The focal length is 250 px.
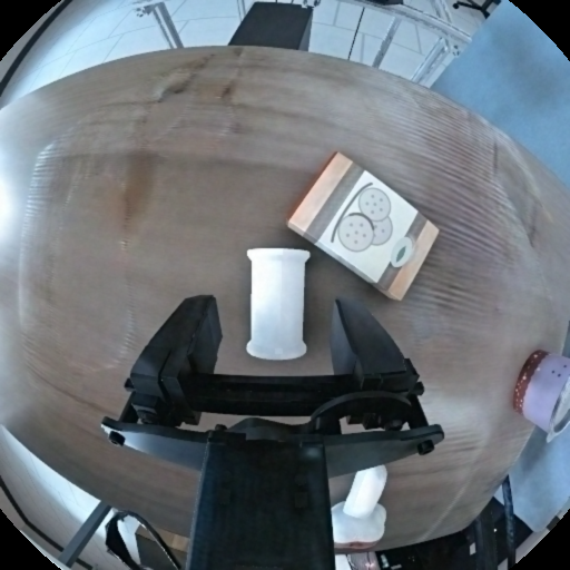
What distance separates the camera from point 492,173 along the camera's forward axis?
13.4cm

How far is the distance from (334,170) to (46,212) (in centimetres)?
22.2

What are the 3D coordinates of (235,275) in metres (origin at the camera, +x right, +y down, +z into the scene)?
(-0.027, -0.005, 0.136)

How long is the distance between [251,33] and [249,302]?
619mm

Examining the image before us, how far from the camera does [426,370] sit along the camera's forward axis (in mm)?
140

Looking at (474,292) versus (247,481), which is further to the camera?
(474,292)

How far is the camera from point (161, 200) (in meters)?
0.133

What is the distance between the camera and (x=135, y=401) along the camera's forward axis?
61 millimetres

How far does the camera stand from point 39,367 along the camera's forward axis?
0.138 m

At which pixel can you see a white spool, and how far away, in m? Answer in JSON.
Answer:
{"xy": [279, 333], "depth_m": 0.109}

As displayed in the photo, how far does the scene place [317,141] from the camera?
132 mm

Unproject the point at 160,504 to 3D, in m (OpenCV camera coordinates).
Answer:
(-0.114, 0.202, 0.145)

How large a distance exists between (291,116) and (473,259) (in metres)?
0.153

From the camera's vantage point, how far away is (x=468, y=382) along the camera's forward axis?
5.56 inches

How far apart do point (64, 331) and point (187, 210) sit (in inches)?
5.42

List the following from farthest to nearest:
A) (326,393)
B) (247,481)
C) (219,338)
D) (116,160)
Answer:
(116,160), (219,338), (326,393), (247,481)

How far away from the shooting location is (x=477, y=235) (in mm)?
136

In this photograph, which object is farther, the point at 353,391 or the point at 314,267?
the point at 314,267
